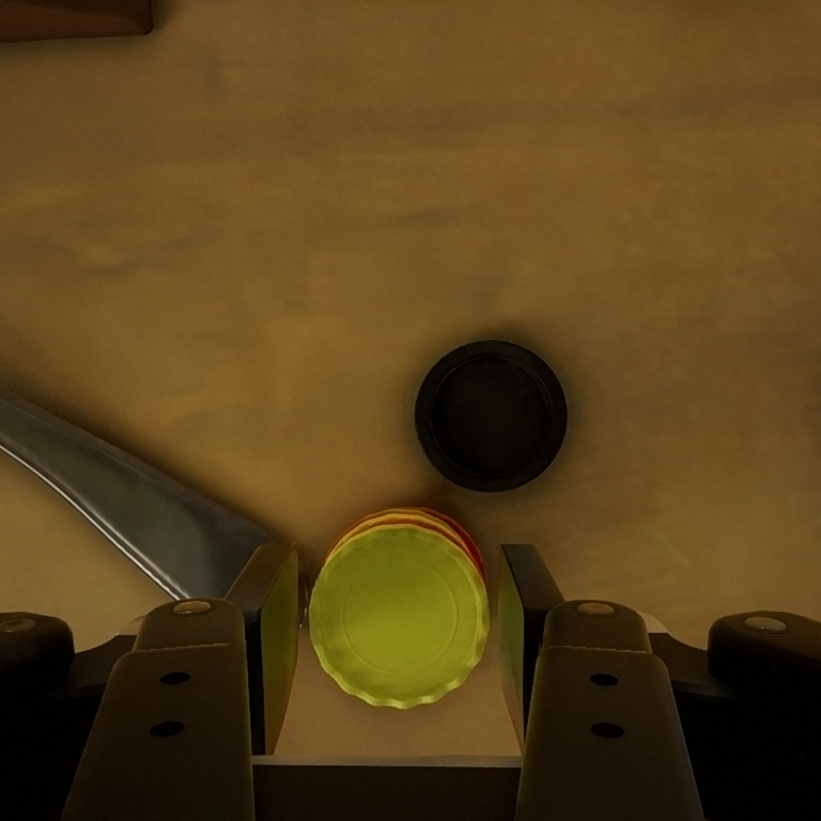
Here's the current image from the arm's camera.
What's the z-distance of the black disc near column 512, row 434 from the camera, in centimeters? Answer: About 17.6 centimeters.
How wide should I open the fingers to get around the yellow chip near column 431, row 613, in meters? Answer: About 0.032 meters.
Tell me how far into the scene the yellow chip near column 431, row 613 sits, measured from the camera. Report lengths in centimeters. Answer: About 14.8 centimeters.
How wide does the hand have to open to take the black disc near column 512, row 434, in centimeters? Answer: About 3.2 centimeters.
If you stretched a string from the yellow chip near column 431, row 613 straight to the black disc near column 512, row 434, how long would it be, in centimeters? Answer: About 4.6 centimeters.
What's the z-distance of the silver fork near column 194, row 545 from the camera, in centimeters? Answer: About 17.8 centimeters.
